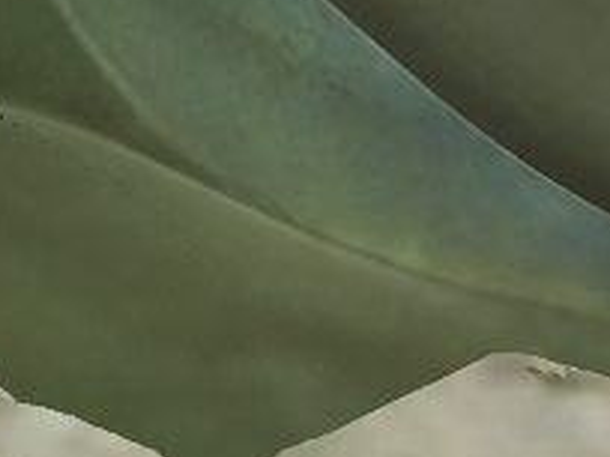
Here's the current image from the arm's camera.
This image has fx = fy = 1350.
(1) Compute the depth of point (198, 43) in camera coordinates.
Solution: ~13.7 centimeters
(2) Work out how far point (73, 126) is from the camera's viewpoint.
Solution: ~14.3 centimeters
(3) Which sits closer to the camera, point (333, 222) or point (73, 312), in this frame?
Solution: point (333, 222)
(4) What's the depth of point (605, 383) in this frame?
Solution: ~7.3 centimeters
